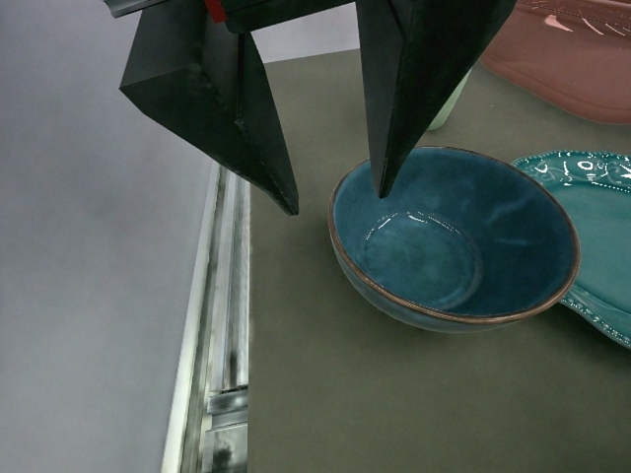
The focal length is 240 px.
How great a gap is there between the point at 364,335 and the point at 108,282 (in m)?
0.177

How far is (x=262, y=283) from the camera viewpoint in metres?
0.209

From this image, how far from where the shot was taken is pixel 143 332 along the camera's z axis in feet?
0.595

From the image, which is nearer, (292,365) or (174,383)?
(292,365)

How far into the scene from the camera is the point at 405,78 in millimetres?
62

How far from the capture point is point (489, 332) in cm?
17.1

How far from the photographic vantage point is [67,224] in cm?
13.8

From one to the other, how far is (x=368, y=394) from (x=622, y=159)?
31.8cm

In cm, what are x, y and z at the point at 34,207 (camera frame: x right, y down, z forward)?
(-14.3, -1.5, 12.3)

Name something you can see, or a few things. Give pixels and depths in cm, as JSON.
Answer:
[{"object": "blue bowl", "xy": [469, 267], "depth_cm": 19.2}]

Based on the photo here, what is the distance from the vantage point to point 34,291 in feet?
0.381

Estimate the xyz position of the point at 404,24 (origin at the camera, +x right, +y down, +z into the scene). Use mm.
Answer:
(20, -47, 54)

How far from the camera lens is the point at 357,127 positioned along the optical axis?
1.141ft

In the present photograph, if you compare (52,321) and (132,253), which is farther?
(132,253)

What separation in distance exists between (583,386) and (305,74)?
0.565 meters

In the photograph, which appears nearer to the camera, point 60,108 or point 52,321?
point 52,321

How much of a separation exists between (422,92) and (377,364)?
161mm

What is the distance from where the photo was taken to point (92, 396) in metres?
0.135
